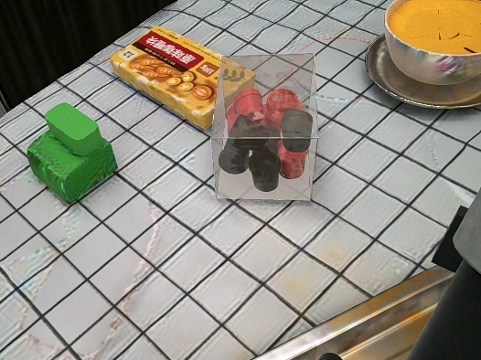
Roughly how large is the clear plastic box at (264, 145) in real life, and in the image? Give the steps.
Real size ≈ 13.2 cm
Edges: (264, 54), (264, 200)
Size in the image = 200 - 54 = 146 px
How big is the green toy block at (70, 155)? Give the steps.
Real size ≈ 7.2 cm
Edges: (48, 126), (93, 186)
Size in the image = √((93 - 48)² + (186 - 126)²) = 75 px
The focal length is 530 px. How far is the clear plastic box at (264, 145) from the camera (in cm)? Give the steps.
Depth = focal length · real size / size in the image = 530 · 13.2 / 146 = 47.9 cm
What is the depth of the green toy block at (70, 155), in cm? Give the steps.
Depth = focal length · real size / size in the image = 530 · 7.2 / 75 = 50.9 cm
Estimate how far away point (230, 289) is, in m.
0.422
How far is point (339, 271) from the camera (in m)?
0.419
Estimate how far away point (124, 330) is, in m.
0.411
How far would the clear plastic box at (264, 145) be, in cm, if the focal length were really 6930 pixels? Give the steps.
Depth = focal length · real size / size in the image = 6930 · 13.2 / 146 = 626.5 cm
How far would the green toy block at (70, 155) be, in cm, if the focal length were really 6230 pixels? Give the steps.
Depth = focal length · real size / size in the image = 6230 · 7.2 / 75 = 598.1 cm
